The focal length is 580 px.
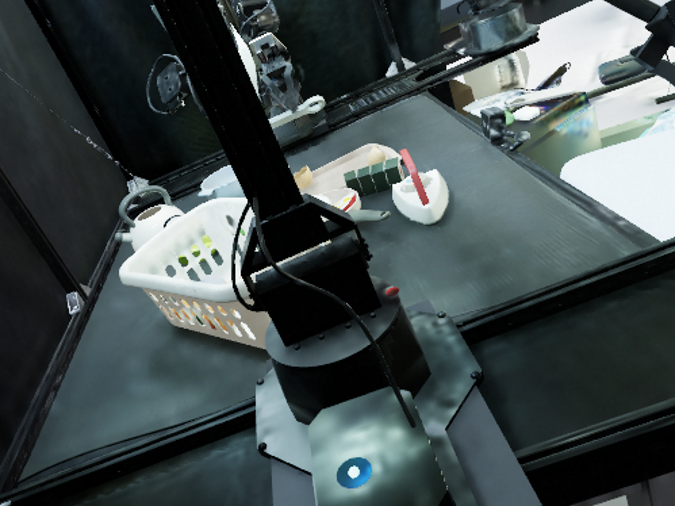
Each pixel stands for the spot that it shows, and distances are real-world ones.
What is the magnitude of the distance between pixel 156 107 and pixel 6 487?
104.6cm

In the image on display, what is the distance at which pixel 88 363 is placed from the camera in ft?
2.694

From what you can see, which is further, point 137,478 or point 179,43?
point 137,478

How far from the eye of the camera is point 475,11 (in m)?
1.312

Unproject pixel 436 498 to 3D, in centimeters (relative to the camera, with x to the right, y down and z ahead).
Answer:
(5.8, 14.7, 36.0)

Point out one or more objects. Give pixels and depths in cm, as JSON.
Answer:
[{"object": "white kettle", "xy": [140, 226], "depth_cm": 106.6}, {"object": "white basket", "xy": [165, 245], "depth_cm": 81.9}]

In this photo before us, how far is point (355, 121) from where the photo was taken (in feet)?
4.398

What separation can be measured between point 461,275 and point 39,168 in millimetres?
808

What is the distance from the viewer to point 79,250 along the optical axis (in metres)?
1.071

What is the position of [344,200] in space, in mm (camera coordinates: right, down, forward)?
(9, -81, 912)

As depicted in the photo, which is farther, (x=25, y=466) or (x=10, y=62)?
(x=10, y=62)

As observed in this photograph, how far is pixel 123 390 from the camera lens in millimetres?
726

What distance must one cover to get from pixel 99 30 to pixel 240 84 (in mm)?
1118

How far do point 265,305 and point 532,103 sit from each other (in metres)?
1.200

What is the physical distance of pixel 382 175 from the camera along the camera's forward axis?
0.939 meters

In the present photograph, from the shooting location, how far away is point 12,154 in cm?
96.3

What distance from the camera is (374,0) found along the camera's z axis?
139.6 centimetres
